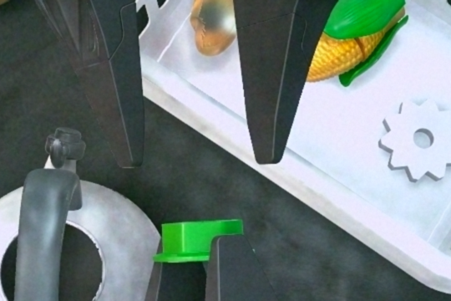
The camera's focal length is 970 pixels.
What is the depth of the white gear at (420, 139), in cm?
59.8
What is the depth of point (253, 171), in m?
0.600
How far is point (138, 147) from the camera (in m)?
0.302
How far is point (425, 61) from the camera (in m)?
0.621
